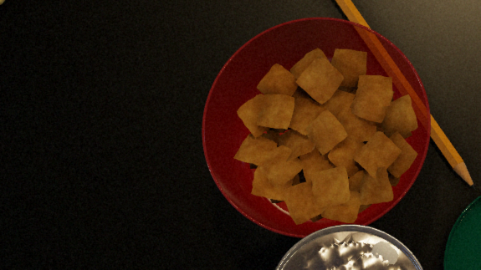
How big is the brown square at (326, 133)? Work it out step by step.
True size ~ 1.8 cm
Edges: (314, 119), (336, 144)
Apparent size = sqrt((336 - 314)**2 + (144 - 119)**2) = 33 px
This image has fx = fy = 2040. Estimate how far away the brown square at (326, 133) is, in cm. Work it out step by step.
Distance from the camera = focal length * true size / apparent size = 2040 * 1.8 / 33 = 111.3 cm
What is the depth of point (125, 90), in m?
1.145
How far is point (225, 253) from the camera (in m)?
1.107
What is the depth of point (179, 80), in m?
1.142
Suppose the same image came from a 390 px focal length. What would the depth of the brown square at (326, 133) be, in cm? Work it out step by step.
Distance from the camera = focal length * true size / apparent size = 390 * 1.8 / 33 = 21.3 cm
